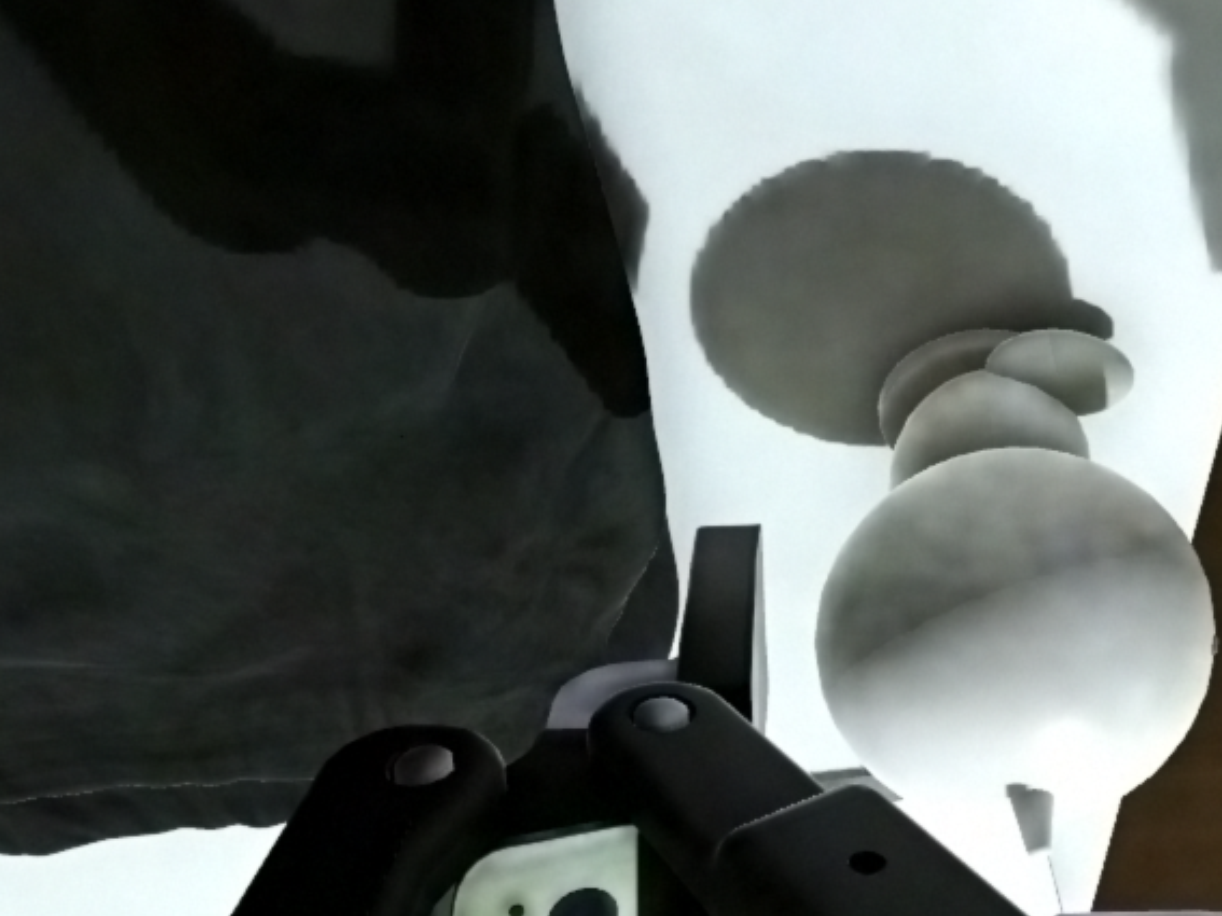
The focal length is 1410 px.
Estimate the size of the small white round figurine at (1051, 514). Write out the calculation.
Actual size ≈ 6.3 cm
Endpoints: (960, 823), (1103, 340)
Apparent size = √((1103 - 960)² + (823 - 340)²) = 504 px
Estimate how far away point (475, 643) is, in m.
0.202
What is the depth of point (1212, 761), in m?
0.613
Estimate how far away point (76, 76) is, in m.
0.136
